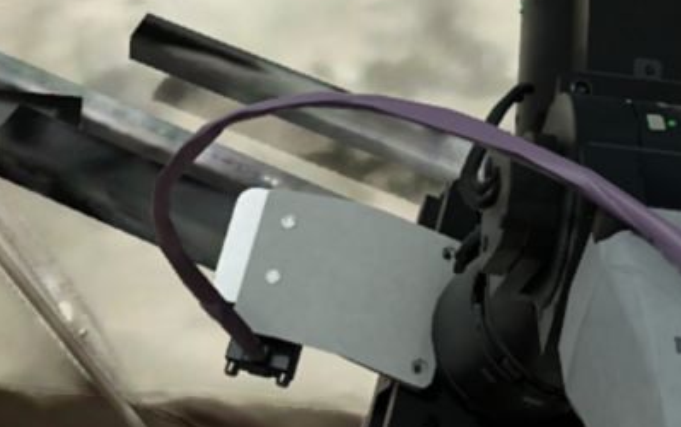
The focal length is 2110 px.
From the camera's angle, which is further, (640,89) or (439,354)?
(439,354)

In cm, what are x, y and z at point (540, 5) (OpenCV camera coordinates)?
(6.0, -6.2, 63.6)

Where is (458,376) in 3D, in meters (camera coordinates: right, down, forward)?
(0.038, 0.052, 0.675)

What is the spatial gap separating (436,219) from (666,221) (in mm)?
243

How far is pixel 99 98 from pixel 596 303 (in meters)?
0.466

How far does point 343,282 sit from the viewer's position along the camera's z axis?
0.692 meters

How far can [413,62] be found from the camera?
39.52 inches

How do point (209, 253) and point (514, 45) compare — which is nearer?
point (209, 253)

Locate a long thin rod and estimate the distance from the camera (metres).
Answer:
(79, 354), 0.838 metres

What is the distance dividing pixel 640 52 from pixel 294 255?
15.1cm

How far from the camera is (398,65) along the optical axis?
1001 mm

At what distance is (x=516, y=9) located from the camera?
1043 millimetres

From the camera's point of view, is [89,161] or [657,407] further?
[89,161]

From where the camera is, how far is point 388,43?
101.0cm

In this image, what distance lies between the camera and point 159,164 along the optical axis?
900 mm

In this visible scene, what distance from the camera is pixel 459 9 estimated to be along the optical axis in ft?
3.399

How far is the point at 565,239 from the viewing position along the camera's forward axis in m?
0.527

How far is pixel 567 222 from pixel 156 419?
14.41 inches
